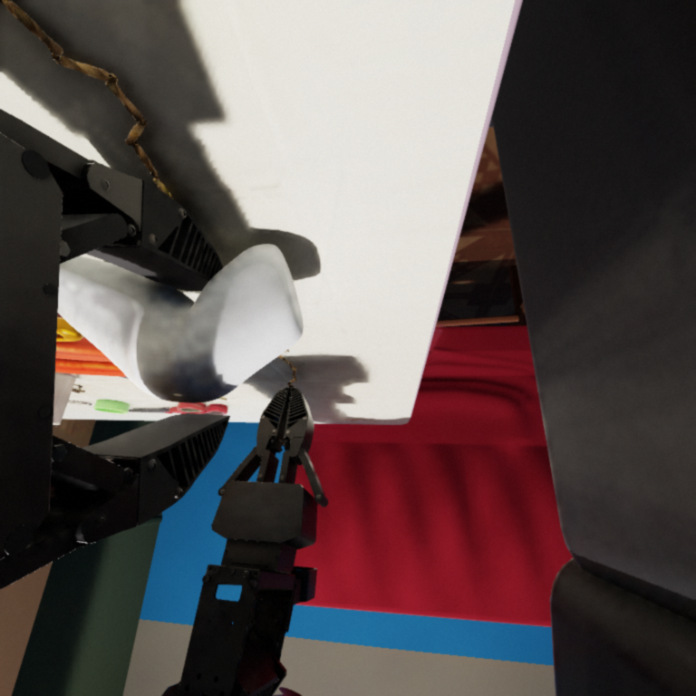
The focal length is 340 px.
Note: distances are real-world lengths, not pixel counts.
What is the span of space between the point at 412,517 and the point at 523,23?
94.3 centimetres

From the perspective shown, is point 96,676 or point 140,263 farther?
point 96,676

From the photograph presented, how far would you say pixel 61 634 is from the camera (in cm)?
121.9

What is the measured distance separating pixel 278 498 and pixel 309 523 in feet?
0.122

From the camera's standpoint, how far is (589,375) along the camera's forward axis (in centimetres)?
17.2

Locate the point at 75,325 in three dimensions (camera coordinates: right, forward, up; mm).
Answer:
(-121, 150, 10)

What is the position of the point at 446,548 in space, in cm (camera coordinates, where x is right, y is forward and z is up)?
(25.0, 86.2, -51.1)

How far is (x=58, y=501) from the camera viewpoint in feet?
0.311

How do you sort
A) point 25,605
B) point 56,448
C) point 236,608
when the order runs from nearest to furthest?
point 56,448 → point 236,608 → point 25,605

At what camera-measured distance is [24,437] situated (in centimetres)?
6.4

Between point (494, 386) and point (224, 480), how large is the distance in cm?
143.8

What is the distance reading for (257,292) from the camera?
147 millimetres

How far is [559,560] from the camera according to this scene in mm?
830

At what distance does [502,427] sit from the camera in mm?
960

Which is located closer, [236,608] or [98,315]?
[98,315]

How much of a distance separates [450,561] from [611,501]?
2.798ft

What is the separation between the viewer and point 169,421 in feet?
0.507
